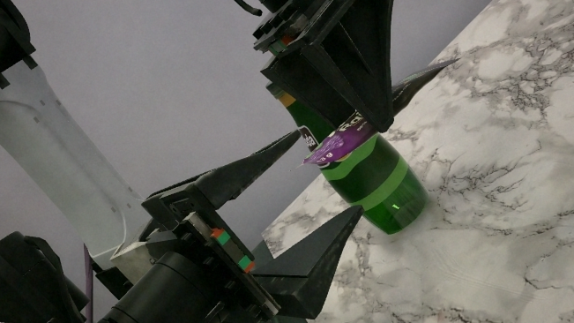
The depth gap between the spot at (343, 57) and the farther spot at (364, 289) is 16.2 centimetres.
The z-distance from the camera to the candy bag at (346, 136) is 40.6 centimetres.
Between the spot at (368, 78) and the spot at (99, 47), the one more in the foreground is the spot at (368, 78).
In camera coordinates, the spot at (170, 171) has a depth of 90.8 centimetres.
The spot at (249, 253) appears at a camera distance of 35.9 centimetres.
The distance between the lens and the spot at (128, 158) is 89.4 centimetres.
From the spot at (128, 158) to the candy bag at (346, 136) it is 55.8 centimetres.
